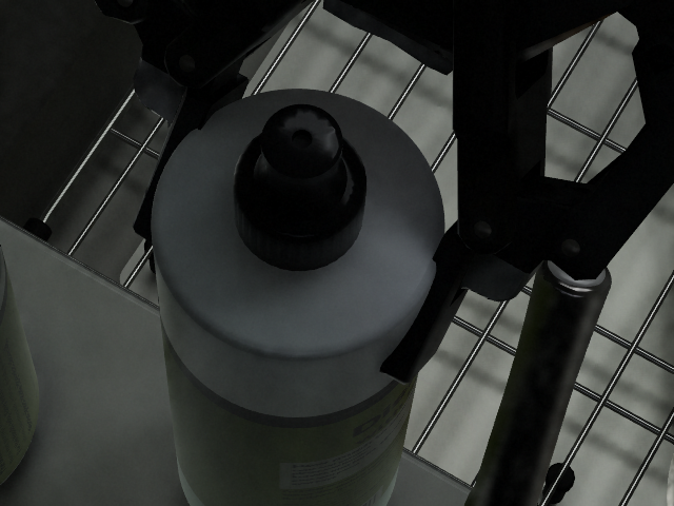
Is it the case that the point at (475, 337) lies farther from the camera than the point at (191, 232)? Yes.
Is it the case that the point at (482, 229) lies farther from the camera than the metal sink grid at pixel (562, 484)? No.
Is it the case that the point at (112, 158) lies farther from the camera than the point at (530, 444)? Yes.
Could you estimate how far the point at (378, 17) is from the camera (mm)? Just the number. 463
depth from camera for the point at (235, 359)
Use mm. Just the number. 477
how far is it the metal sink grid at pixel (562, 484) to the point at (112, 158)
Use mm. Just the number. 237
